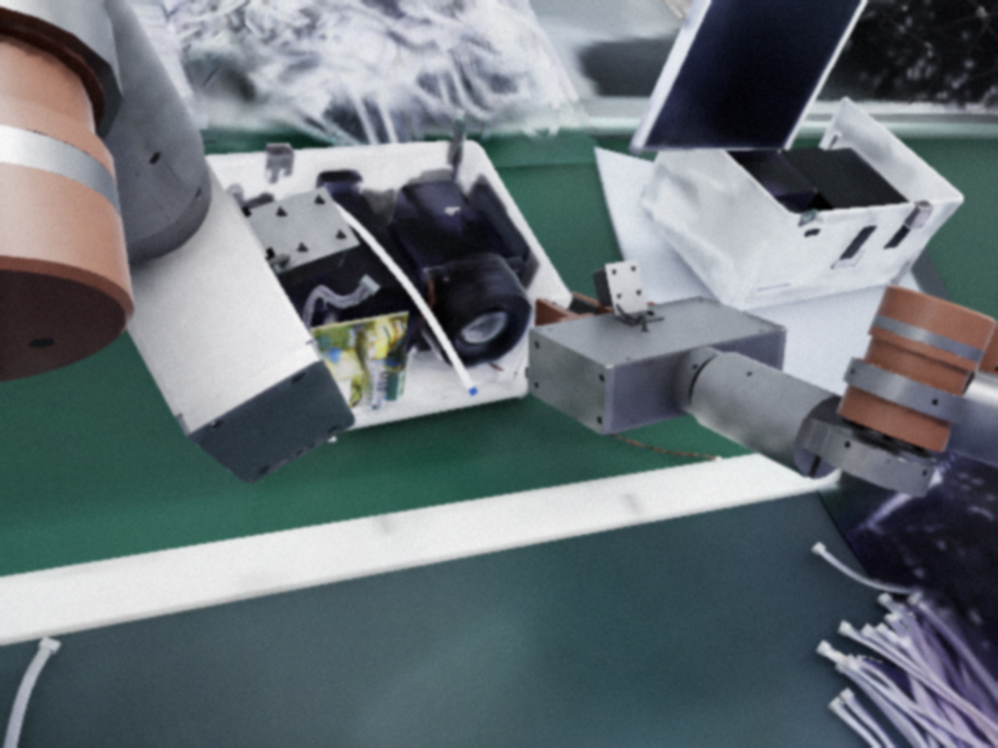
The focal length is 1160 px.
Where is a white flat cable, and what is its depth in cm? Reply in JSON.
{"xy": [437, 326], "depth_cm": 80.1}
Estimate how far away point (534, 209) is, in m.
1.092
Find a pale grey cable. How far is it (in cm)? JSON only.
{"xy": [38, 664], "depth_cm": 60.7}
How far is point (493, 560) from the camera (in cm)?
78.5
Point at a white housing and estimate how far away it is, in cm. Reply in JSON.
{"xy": [849, 195], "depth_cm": 106.7}
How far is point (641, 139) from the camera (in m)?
0.615
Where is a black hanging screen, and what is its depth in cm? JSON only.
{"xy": [708, 94], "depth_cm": 61.6}
